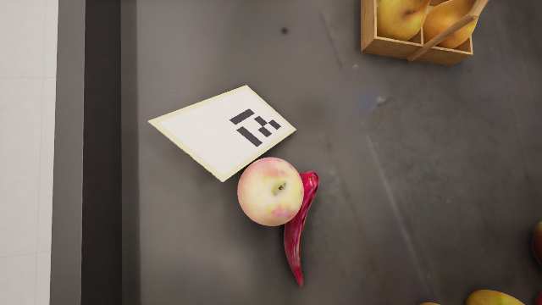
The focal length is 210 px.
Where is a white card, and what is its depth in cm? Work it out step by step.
Pixel: (216, 138)
Opposite edges: (204, 100), (249, 163)
Apparent size = sqrt((249 - 204)**2 + (163 - 100)**2) = 77 px
Actual size ~ 9.7 cm
Distance from the camera = focal length * actual size / apparent size = 210 * 9.7 / 77 = 26.5 cm
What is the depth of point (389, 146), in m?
0.343
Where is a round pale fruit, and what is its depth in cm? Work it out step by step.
Pixel: (273, 202)
Opposite edges: (271, 157), (271, 226)
Apparent size = 226 - 157 = 69 px
Actual size ~ 8.0 cm
Distance from the camera = focal length * actual size / apparent size = 210 * 8.0 / 69 = 24.3 cm
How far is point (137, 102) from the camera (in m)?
0.287
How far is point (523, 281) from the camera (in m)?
0.354
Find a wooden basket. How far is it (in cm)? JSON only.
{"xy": [445, 58], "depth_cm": 36.0}
